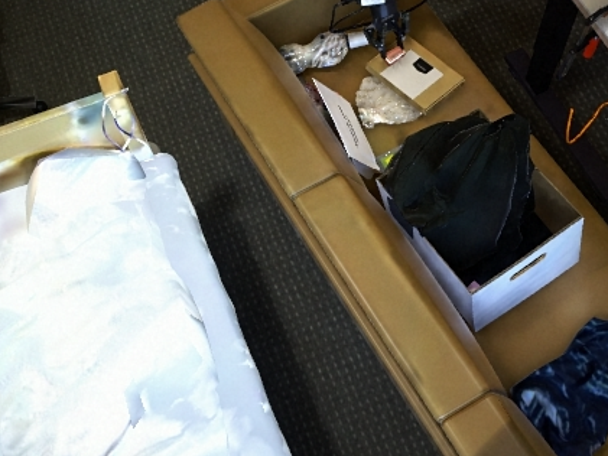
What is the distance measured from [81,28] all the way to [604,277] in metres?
2.05

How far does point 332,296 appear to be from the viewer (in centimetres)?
275.2

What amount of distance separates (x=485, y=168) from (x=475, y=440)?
60.4cm

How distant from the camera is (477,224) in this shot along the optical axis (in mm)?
2049

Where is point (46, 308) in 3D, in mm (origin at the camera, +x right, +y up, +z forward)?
(-593, -185, 1992)

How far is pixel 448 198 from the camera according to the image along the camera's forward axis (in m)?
2.08

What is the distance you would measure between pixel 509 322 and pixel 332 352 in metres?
0.63

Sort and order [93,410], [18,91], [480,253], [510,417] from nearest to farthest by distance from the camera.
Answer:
1. [510,417]
2. [93,410]
3. [480,253]
4. [18,91]

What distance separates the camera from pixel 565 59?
301.1cm

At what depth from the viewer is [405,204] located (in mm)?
2091

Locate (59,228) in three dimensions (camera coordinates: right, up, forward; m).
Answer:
(-0.581, -0.002, 2.059)

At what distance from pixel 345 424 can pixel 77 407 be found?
92.8 cm

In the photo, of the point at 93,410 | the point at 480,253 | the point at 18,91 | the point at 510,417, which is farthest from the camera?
the point at 18,91

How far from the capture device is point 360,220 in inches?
76.50

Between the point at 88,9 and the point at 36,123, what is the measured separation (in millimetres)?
1477

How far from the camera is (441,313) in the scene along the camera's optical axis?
186.5cm

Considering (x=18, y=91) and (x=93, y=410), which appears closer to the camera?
(x=93, y=410)

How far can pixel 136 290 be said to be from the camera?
2033 millimetres

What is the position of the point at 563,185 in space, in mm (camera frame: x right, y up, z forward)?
(698, 114, 2380)

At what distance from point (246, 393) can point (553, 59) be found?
1.45 m

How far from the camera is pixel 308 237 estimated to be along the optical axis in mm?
2086
